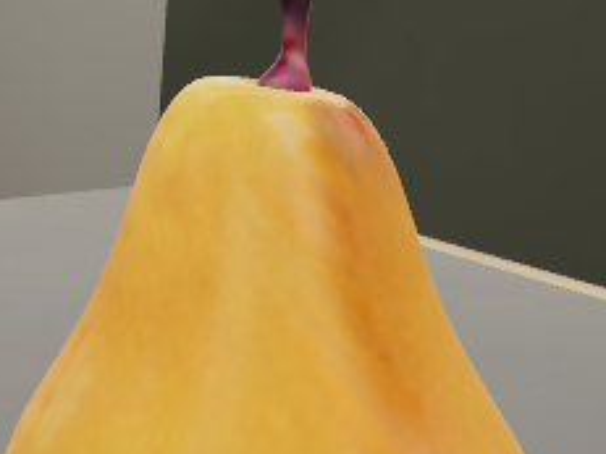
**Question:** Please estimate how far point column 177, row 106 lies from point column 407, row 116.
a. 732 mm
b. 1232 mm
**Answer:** a

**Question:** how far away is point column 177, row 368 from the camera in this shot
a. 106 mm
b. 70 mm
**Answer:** a

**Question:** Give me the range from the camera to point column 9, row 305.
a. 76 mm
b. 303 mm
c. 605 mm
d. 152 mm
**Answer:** b

